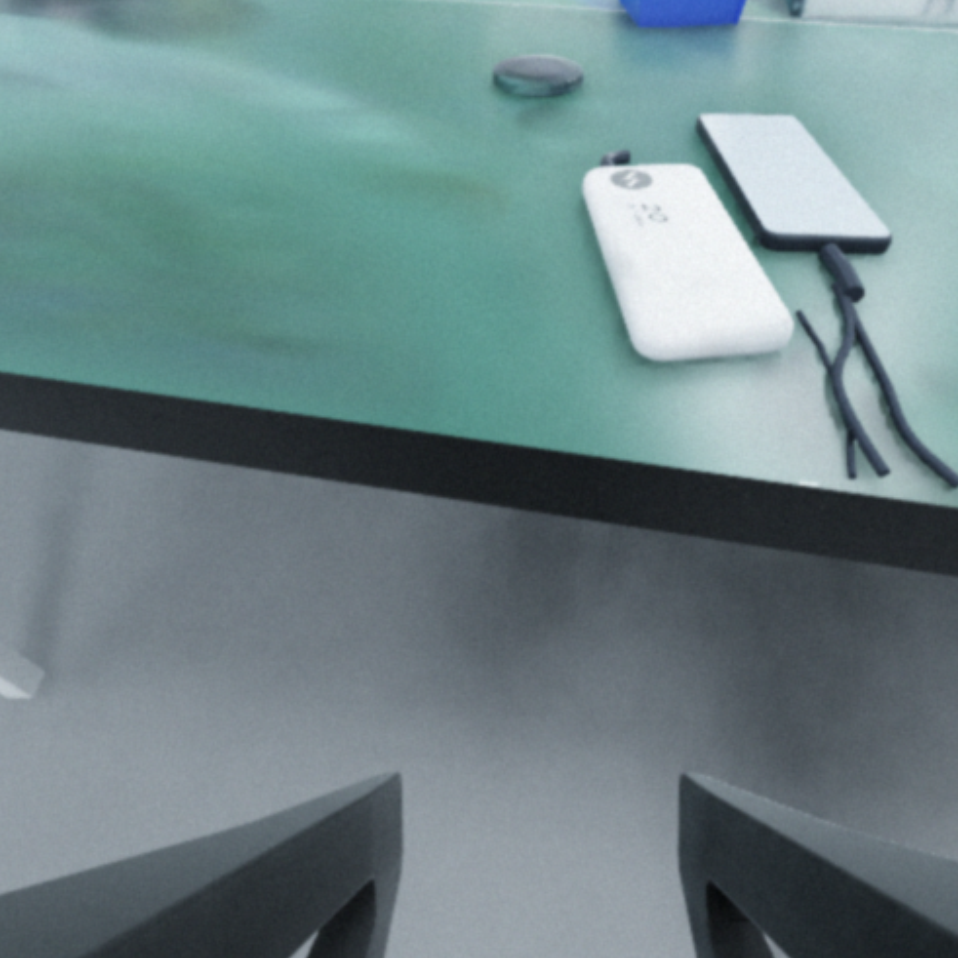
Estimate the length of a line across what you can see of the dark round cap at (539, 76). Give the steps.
True size ≈ 6.8 cm
Edges: (492, 76), (582, 76)
Size in pixels = 582 - 492 = 90 px
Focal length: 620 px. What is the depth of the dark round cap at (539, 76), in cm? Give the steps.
Depth = focal length × true size / size in pixels = 620 × 6.8 / 90 = 46.8 cm
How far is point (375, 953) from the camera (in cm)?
7.5
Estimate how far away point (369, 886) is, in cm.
7.5
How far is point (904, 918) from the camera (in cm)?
3.7
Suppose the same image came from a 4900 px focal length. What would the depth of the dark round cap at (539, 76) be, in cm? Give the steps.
Depth = focal length × true size / size in pixels = 4900 × 6.8 / 90 = 370.2 cm
